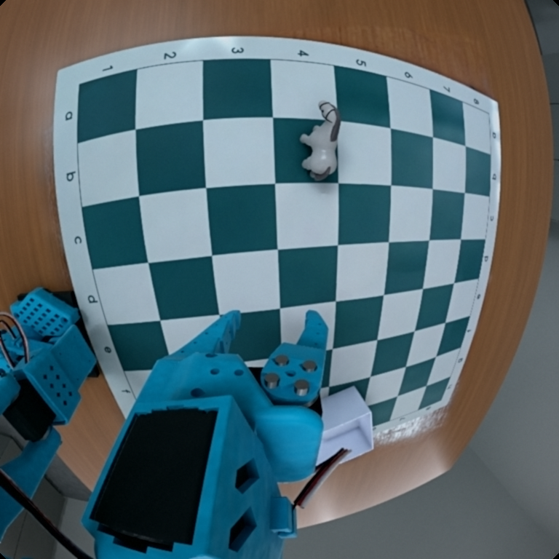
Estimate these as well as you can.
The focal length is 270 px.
Operator: What's the straight-line gap from fingertip to the grey toy horse? Reply in plain English.
Robot: I estimate 12.7 cm.
Operator: Please say if pixel (x=289, y=324) is on the left or right of the tool. Reply in plain English.
Robot: right
Operator: closer to the fingers: pixel (x=263, y=354) or pixel (x=410, y=285)
Reply in plain English.
Robot: Pixel (x=263, y=354) is nearer.
Operator: In the wrist image, what vertical offset does pixel (x=289, y=324) have from the end effector's pointing axis? Reply in plain English.
Robot: Moving 5.8 cm down aligns it.
Operator: How much does the wrist need to advance for the fingertips to be even with pixel (x=289, y=324)? Reply in plain English.
Robot: Around 7.7 cm forward.
